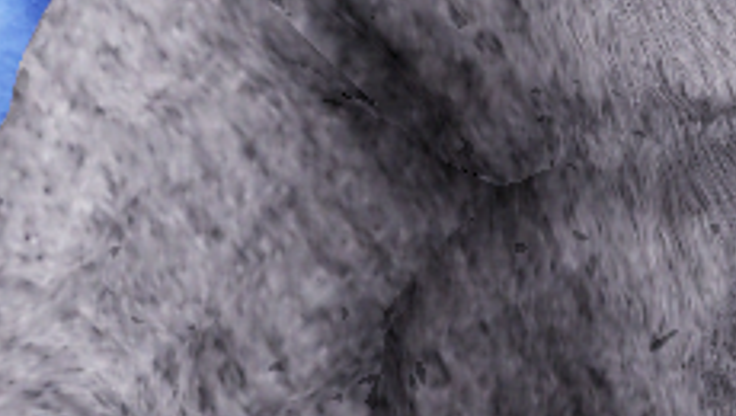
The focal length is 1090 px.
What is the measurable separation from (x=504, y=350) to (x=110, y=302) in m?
0.076

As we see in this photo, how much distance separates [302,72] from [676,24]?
7.1cm

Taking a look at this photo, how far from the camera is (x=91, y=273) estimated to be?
211mm

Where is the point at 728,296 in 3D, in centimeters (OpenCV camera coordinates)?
(6.7, 1.6, 20.1)

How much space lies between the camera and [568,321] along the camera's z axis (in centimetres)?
20.6

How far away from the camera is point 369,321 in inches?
8.52

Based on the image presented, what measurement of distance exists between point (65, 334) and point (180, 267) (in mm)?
25

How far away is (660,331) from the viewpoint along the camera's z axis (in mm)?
203

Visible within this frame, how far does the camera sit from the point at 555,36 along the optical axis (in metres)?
0.193

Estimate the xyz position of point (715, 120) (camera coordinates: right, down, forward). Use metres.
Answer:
(0.068, -0.017, 0.211)

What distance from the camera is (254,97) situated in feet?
0.683

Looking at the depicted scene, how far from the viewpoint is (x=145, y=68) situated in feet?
0.682

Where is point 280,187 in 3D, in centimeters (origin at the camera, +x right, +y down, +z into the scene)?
(-1.7, -0.4, 21.0)

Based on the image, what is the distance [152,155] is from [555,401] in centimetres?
9.2

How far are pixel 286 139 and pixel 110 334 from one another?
0.164 ft

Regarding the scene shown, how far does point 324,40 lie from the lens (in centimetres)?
20.5

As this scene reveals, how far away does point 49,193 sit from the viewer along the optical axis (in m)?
0.207

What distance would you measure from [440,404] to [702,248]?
0.057 m
